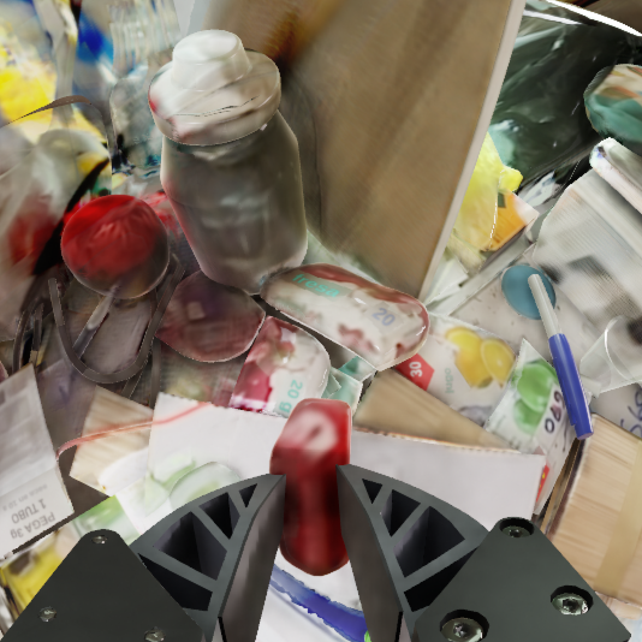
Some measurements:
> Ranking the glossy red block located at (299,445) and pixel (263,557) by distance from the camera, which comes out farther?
glossy red block located at (299,445)
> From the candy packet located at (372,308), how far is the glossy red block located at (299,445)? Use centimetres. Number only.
12.1
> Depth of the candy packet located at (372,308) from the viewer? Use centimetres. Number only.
22.3
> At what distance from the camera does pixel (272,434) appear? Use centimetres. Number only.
20.9
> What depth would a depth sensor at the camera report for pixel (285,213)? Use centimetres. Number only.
23.4
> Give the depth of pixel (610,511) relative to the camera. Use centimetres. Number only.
20.4
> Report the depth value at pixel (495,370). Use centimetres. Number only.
24.2
